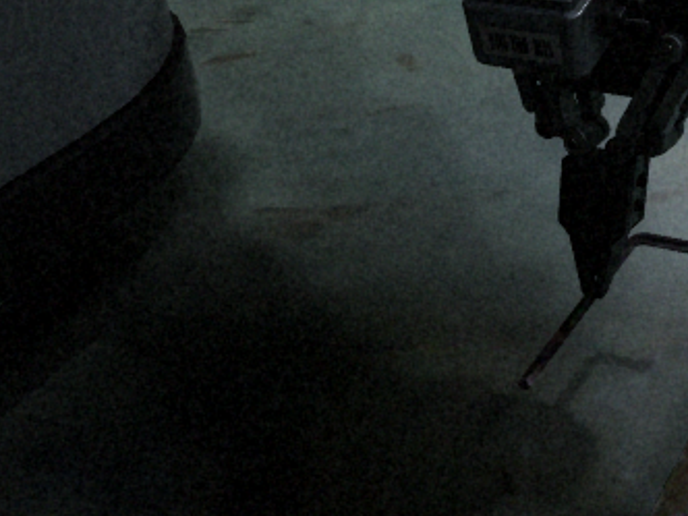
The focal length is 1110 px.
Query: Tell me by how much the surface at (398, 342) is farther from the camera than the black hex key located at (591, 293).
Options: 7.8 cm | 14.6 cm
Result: 7.8 cm
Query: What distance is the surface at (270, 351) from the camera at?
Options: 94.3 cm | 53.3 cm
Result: 53.3 cm
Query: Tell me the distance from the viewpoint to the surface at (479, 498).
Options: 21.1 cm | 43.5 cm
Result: 43.5 cm
